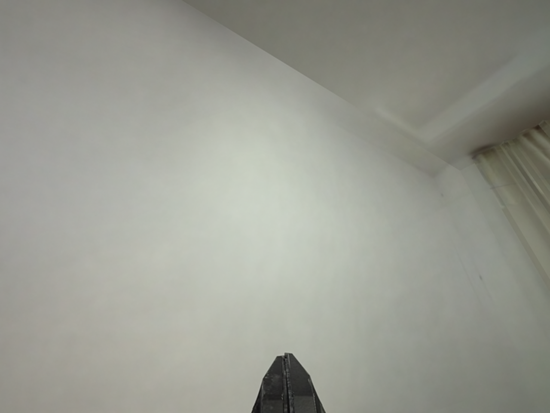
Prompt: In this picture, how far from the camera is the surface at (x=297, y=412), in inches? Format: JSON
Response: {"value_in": 3.0}

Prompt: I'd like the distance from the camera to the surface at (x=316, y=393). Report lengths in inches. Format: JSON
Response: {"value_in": 3.5}

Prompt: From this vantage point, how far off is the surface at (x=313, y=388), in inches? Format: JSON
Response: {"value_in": 3.5}

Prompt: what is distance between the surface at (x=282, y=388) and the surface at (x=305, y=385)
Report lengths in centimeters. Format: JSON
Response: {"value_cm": 0.8}

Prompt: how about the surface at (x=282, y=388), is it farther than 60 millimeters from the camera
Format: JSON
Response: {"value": true}

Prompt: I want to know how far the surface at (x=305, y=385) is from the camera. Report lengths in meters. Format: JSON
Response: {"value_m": 0.086}

